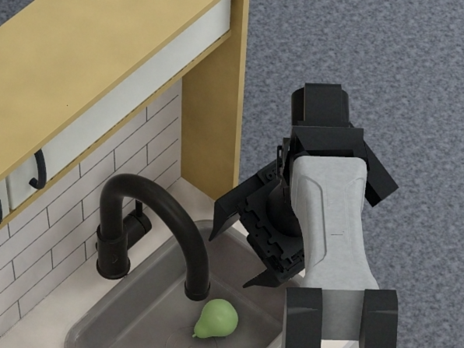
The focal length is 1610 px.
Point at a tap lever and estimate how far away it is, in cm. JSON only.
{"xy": [144, 222], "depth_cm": 172.0}
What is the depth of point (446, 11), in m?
2.886
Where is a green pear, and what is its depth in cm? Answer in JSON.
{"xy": [218, 314], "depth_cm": 174.2}
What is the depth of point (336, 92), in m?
1.543
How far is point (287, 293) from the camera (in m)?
1.288
